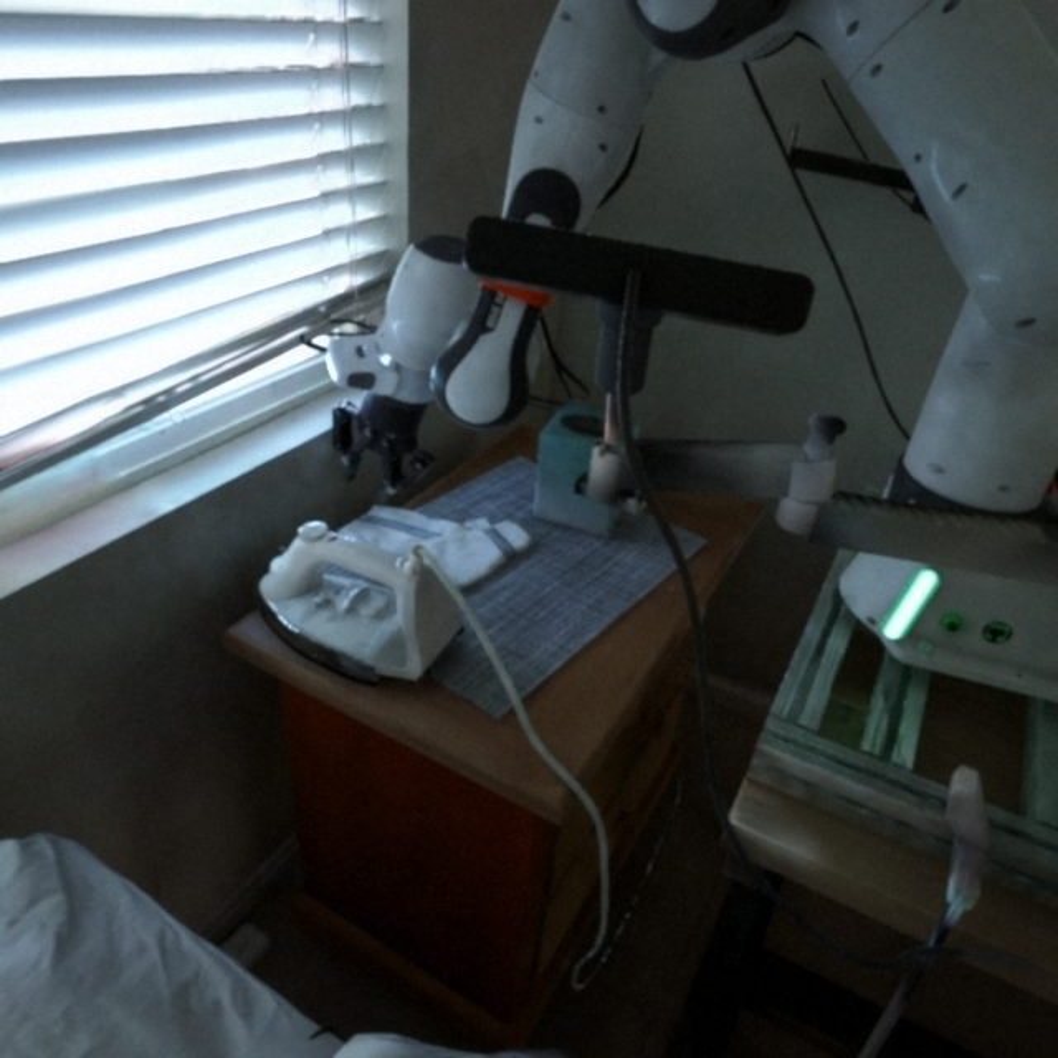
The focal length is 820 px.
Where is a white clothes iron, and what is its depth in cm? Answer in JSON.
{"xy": [346, 647], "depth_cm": 83.8}
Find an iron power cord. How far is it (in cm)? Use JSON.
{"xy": [554, 766], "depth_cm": 74.3}
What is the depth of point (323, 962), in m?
1.22
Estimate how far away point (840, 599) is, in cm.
83.0
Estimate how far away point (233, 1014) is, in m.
0.57
